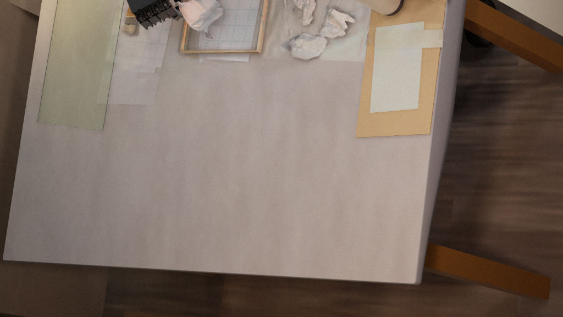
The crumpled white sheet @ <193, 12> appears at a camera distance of 4.9m.
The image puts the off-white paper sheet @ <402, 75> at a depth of 4.5m.
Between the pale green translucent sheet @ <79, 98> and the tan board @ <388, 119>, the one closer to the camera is the tan board.
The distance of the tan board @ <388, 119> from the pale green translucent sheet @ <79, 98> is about 1.2m.
